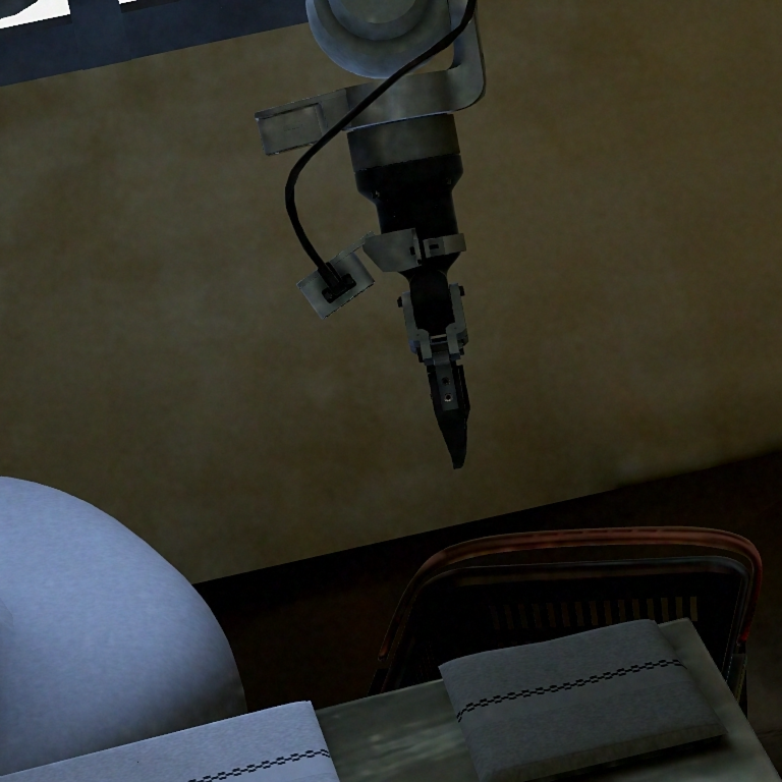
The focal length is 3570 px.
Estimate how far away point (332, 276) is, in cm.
224.1
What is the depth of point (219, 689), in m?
2.517
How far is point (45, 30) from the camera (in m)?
2.863
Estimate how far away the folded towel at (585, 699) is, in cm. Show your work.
Real span ≈ 14.0 cm
Opposite edges: (461, 729), (691, 675)
Apparent span = √((691 - 461)² + (729 - 675)²) = 236 px
Depth = focal length × real span / apparent span = 3570 × 14.0 / 236 = 211.8 cm
